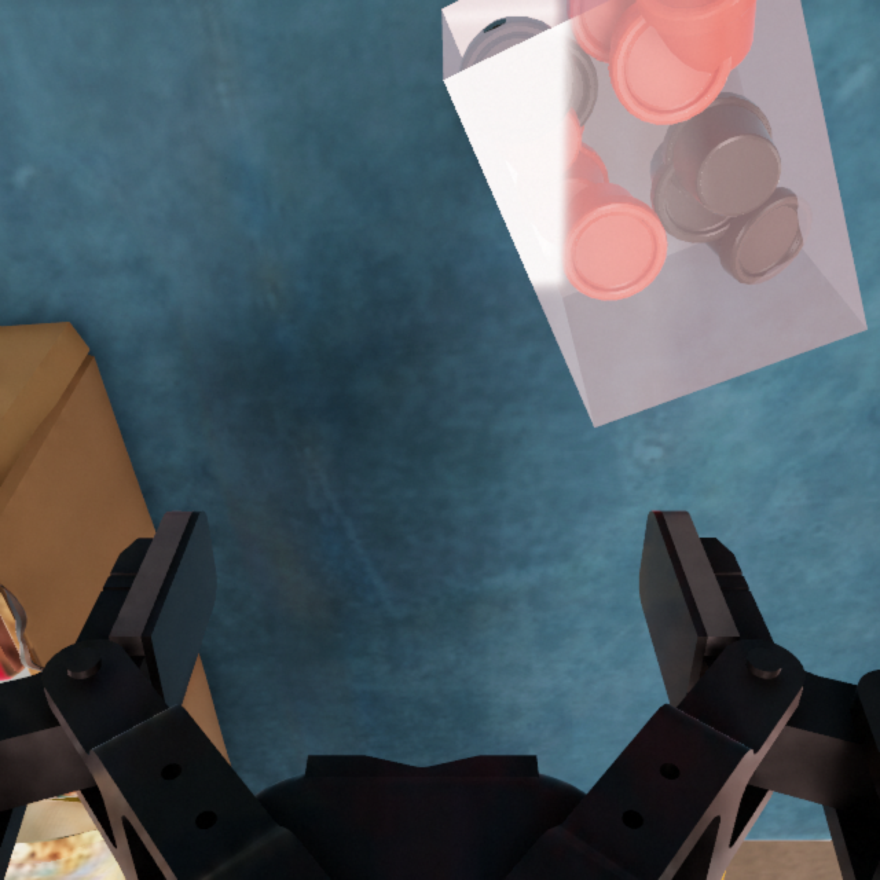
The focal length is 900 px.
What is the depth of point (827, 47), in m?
0.284
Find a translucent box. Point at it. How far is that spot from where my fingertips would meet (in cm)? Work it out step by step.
Where the fingertips would meet: pixel (428, 530), depth ≈ 18.3 cm
Translucent box: pixel (652, 151), depth ≈ 21.7 cm
Forward = object depth - fingertip depth = 21.7 - 18.3 = 3.4 cm
Right of the fingertips ≈ 5.4 cm
Down from the fingertips ≈ -8.8 cm
Total distance = √(forward² + right² + down²) = √(3.4² + 5.4² + (-8.8)²) = 10.9 cm
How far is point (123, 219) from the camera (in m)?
0.317
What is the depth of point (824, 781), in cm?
13.3
